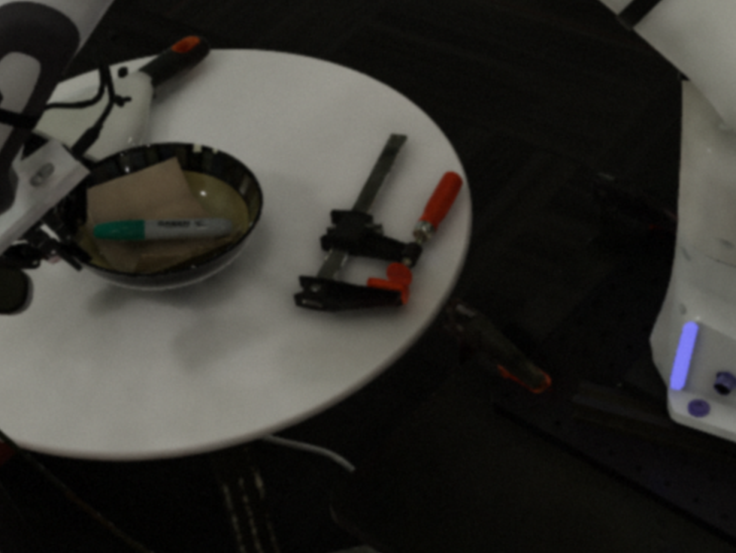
The green marker @ <212, 230> has a depth from the camera of 1.5 m.
Pixel <39, 371> lies at roughly 1.4 m from the camera.
Pixel <539, 516> appears at a camera distance of 1.1 m.
A string stretched from pixel <572, 354> to the green marker @ <212, 230> would measure 0.4 m.
The distance between the lens and pixel <127, 501> is 2.2 m.
In this image, the depth of pixel <429, 76> is roughly 2.9 m.
